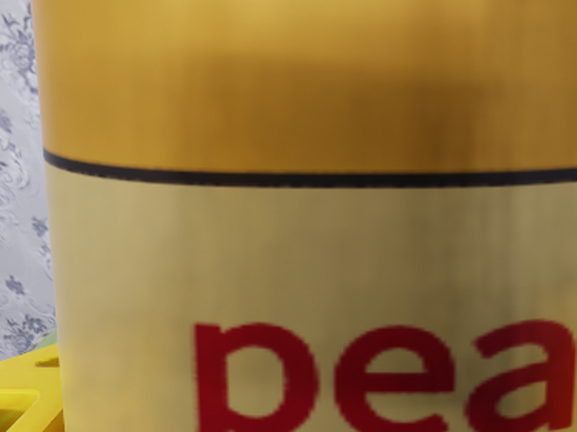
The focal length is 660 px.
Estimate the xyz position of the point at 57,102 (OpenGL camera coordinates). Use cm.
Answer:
(-1.8, 0.9, -5.4)

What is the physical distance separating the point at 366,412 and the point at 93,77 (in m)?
0.033

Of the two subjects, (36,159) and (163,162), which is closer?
(163,162)

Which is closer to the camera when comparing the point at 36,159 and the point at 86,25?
the point at 86,25

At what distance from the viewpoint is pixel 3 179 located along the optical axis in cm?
36.5

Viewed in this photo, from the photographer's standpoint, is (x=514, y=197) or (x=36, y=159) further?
(x=36, y=159)

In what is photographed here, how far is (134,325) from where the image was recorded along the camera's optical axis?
0.053 m

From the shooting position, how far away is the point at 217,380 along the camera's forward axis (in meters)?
0.051

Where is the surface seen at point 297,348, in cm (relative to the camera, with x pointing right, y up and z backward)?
(0.1, -1.0, -5.0)

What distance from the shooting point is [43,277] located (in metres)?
0.398

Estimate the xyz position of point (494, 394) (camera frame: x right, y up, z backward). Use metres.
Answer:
(0.016, -0.014, -0.050)

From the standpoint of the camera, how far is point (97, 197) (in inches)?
2.05

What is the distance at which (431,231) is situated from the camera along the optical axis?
46 mm

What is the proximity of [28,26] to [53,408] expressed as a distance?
274 millimetres

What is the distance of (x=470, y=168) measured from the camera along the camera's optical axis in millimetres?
45

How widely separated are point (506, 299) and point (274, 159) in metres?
0.020

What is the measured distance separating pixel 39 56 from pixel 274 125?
2.4 centimetres

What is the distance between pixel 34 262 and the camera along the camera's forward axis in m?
0.393

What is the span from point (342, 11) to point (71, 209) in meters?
0.028

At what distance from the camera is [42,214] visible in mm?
371
